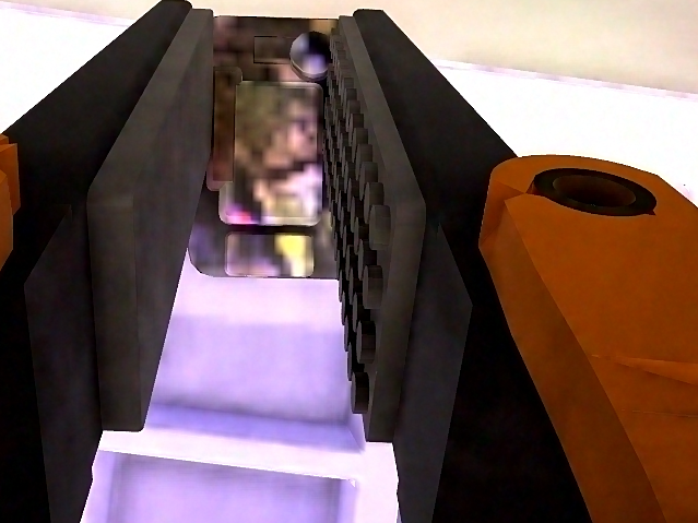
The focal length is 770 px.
[INFO] the spot at (x=237, y=259) depth (from camera) (cm): 11.2
[INFO] depth reading for the spot at (x=217, y=278) (cm): 15.0
[INFO] the spot at (x=306, y=182) distance from lens (cm): 11.2
[INFO] the spot at (x=309, y=144) z-depth (cm): 11.2
[INFO] depth offset the spot at (x=193, y=276) relative to the spot at (x=613, y=205) (cm): 10.6
